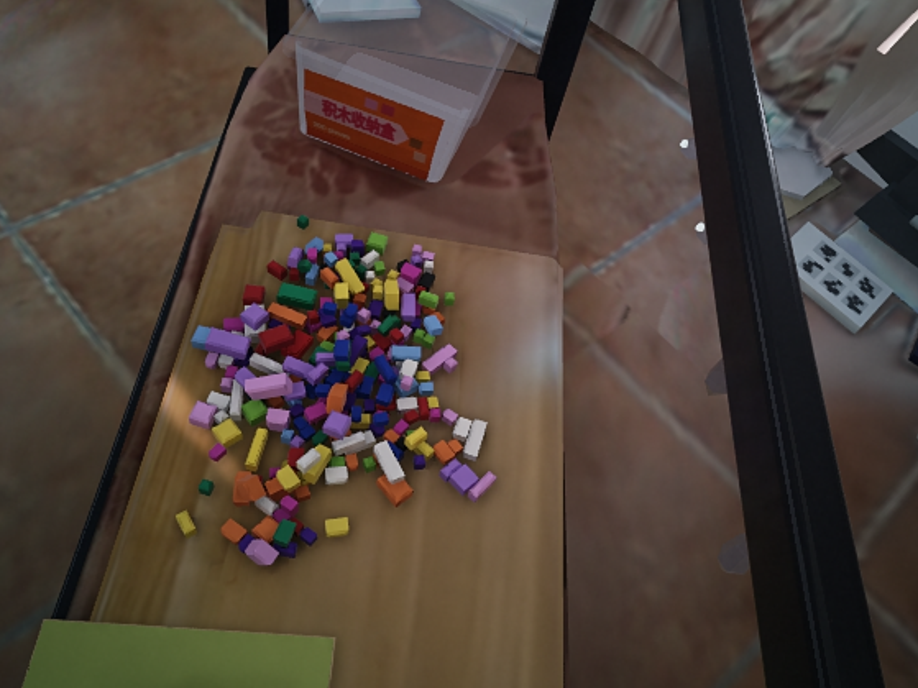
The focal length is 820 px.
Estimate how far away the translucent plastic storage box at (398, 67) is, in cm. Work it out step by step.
Real size ≈ 20.1 cm
Edge pixels: (292, 27), (487, 101)
Size in pixels = √((487 − 292)² + (101 − 27)²) = 209 px
Distance = focal length × real size ÷ size in pixels = 820 × 20.1 ÷ 209 = 78.9 cm
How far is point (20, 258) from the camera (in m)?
1.274
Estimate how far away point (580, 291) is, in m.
1.412
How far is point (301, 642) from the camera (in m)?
0.557
